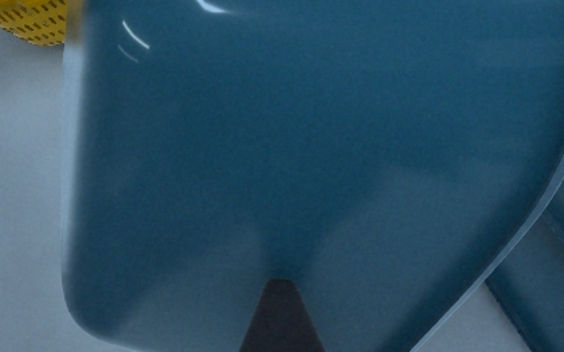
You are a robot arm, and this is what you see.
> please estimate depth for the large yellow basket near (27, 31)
That's 52.3 centimetres.
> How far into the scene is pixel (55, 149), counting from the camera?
47.1 centimetres or so.
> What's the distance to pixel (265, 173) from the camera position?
9.2 centimetres from the camera.
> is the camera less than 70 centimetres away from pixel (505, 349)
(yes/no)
yes
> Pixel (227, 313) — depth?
Depth: 11.7 centimetres.
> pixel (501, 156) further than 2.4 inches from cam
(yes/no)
yes
